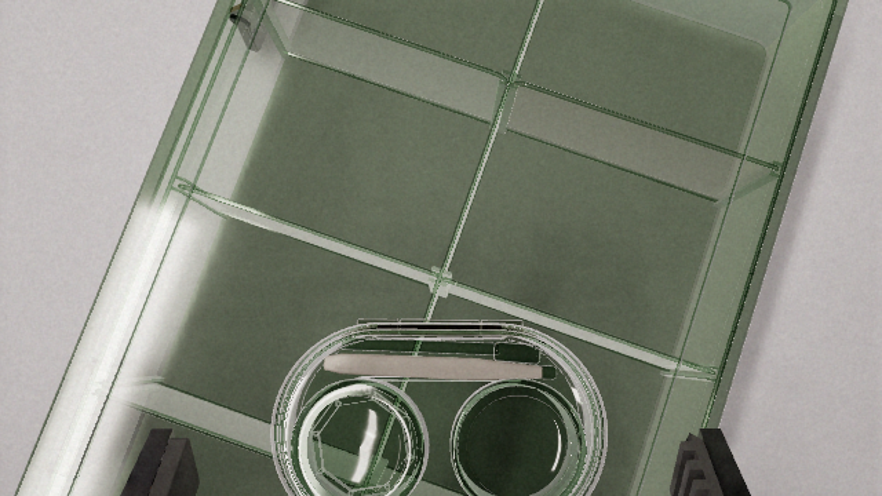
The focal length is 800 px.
[request] Does the TCP fall short of pixel x=757, y=466 after 3.2 cm along its heading?
Options: No | Yes
[reply] Yes
[request] Is the gripper more to the left than pixel x=757, y=466 is?
Options: No | Yes
[reply] Yes
[request] Does reaching pixel x=124, y=115 mean moving the hand left or right?
Options: right | left
[reply] left
[request] Sideways, where's pixel x=834, y=121 compared to the fingertips?
Options: 10.9 cm right | 10.9 cm left
[reply] 10.9 cm right
